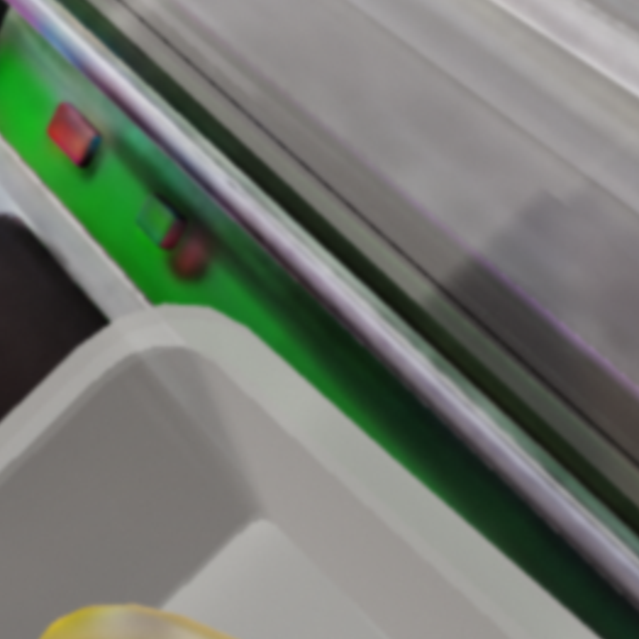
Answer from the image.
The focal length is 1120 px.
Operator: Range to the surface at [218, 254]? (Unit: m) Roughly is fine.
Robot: 0.25 m
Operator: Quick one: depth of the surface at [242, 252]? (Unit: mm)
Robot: 250 mm
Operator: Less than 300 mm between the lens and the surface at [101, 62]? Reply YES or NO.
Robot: YES
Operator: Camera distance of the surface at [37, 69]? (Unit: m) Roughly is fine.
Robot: 0.30 m
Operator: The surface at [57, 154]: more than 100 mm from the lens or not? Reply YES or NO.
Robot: YES
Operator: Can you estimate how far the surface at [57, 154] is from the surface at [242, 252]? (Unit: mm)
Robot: 71 mm
